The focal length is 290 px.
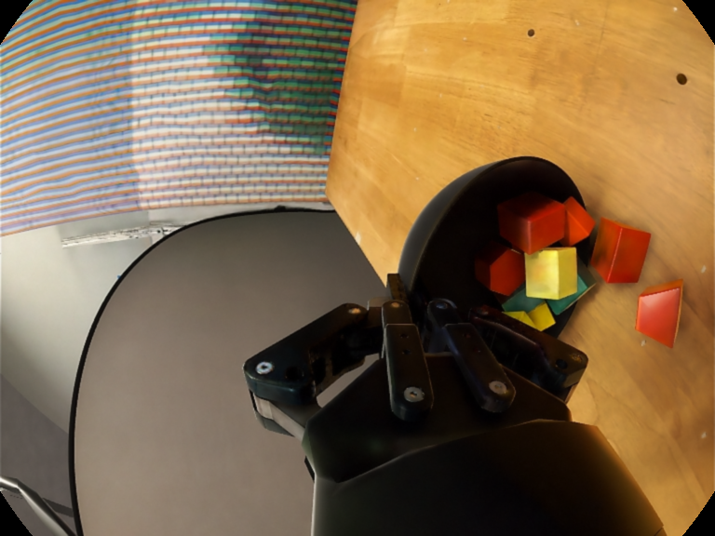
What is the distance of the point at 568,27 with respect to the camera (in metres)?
0.149

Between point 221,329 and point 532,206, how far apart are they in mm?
752

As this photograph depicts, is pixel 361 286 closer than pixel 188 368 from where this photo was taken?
No

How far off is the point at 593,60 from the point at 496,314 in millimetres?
244

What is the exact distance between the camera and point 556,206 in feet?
0.534

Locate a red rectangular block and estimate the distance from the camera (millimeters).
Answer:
(541,220), 161 millimeters

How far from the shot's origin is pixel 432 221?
0.466 feet

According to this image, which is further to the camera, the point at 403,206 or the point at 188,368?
the point at 188,368

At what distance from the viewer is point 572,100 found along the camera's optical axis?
17.7cm

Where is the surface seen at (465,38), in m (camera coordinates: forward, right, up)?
(0.267, 0.136, 0.288)

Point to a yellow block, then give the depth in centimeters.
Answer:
[544,274], 17.3 centimeters

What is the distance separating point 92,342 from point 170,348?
0.271 metres

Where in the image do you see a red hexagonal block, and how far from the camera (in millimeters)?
[494,259], 202 millimeters

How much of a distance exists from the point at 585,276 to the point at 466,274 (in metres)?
0.100

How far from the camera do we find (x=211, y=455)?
467 mm

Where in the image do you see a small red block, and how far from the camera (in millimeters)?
[574, 233], 169 millimeters

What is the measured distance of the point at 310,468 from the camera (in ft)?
0.223

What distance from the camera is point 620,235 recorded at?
135 millimetres

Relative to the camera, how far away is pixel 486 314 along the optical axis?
0.391 feet

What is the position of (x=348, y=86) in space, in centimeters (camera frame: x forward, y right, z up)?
(59.5, -2.1, 43.1)
